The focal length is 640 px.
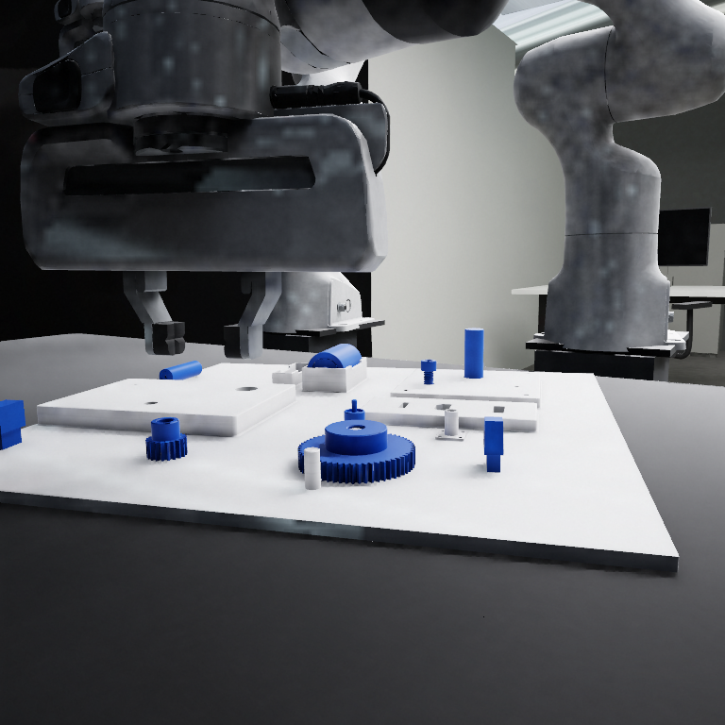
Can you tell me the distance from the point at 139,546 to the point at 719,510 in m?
0.254

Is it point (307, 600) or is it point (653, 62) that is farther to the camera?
point (653, 62)

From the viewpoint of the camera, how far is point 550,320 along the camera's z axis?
834 millimetres

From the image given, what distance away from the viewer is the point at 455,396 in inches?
18.53

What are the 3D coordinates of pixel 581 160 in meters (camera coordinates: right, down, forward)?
(0.263, -0.243, 0.765)

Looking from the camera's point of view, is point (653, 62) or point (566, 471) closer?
point (566, 471)

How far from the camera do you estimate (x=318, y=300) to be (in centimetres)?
103.1

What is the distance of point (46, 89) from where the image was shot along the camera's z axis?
1.043 ft

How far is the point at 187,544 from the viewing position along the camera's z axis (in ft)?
0.855

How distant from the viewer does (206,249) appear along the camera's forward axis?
321mm

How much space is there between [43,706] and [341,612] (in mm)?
87

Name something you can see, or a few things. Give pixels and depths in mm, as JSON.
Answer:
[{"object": "blue peg", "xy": [470, 335], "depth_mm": 530}, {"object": "large blue cylinder", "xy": [351, 358], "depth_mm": 554}]

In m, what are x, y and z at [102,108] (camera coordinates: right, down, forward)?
(-0.126, -0.123, 0.307)

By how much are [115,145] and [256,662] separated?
0.258m

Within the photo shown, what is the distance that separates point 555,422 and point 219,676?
299 mm

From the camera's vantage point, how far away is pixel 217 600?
0.216m

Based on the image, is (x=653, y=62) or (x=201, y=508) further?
(x=653, y=62)

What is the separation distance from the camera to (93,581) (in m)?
0.231
